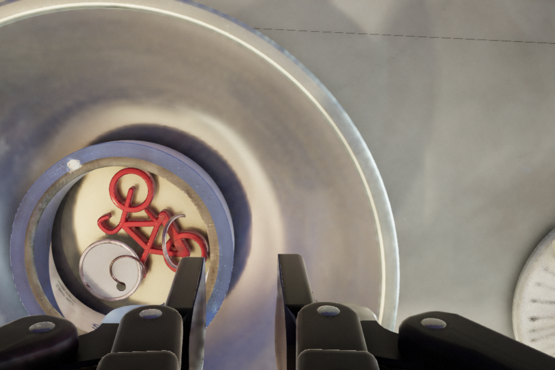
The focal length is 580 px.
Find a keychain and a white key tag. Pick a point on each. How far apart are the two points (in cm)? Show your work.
Keychain: at (158, 220), depth ~ 26.4 cm
White key tag: at (102, 274), depth ~ 27.0 cm
Offset in the image plane ~ 3.7 cm
Depth offset = 27.0 - 26.4 = 0.6 cm
Distance = sqrt(offset in the image plane**2 + depth offset**2) = sqrt(3.7**2 + 0.6**2) = 3.7 cm
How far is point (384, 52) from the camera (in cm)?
25.9
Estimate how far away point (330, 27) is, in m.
0.257
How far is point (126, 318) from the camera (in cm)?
10.9
